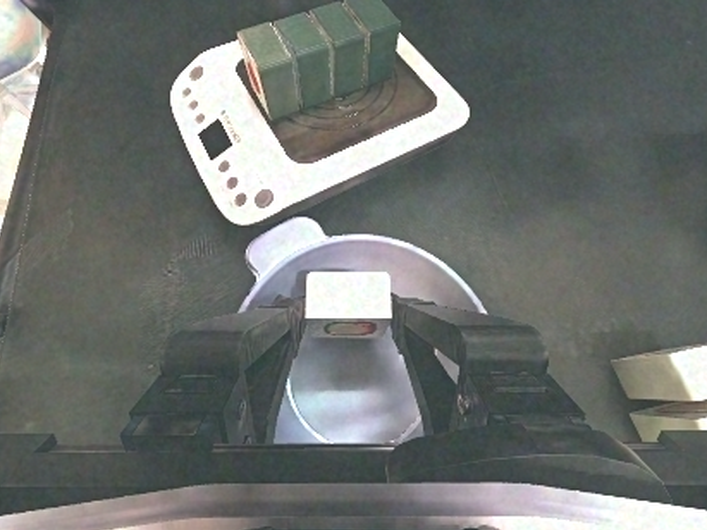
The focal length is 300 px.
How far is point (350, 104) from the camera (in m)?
0.209
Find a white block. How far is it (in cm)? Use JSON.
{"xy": [687, 365], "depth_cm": 14.3}
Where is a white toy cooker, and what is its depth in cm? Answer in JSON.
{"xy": [375, 140], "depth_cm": 19.8}
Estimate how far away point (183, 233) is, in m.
0.213
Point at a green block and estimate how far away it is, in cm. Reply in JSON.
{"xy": [262, 67], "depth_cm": 16.9}
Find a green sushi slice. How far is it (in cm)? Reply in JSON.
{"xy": [295, 38], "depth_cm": 17.6}
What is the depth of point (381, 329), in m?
0.145
